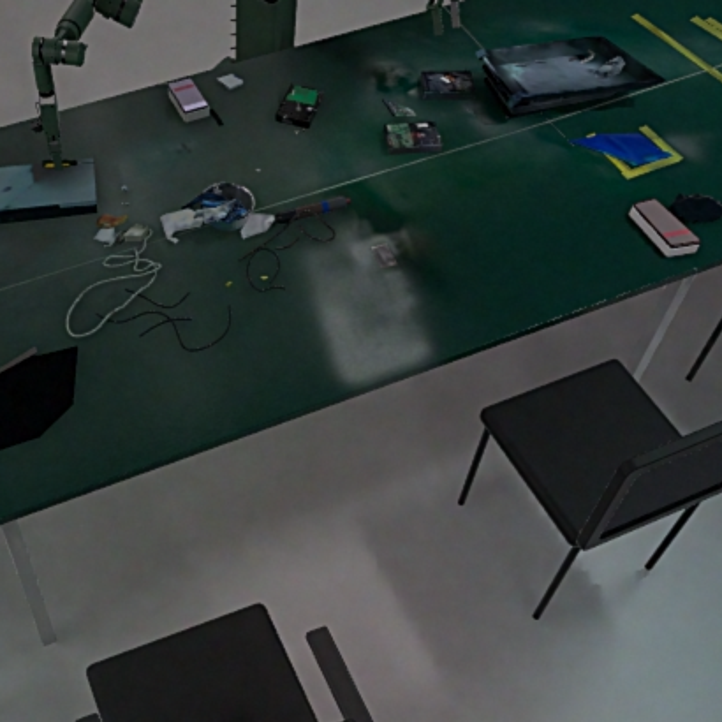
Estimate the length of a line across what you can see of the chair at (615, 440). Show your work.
Actual size ~ 56.0 cm
Endpoints: (584, 368), (664, 550)
Size in pixels = sqrt((664 - 584)**2 + (550 - 368)**2) = 199 px
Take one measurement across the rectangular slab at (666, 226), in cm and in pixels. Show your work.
Actual size ~ 17.8 cm
Endpoints: (639, 201), (687, 246)
Size in pixels = sqrt((687 - 639)**2 + (246 - 201)**2) = 66 px
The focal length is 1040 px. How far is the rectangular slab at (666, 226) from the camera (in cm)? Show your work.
Depth = focal length * actual size / size in pixels = 1040 * 17.8 / 66 = 280.5 cm
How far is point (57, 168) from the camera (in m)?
2.759
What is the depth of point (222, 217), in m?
2.657
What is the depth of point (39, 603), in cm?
265.5
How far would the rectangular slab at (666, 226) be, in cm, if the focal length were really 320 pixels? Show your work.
Depth = focal length * actual size / size in pixels = 320 * 17.8 / 66 = 86.3 cm
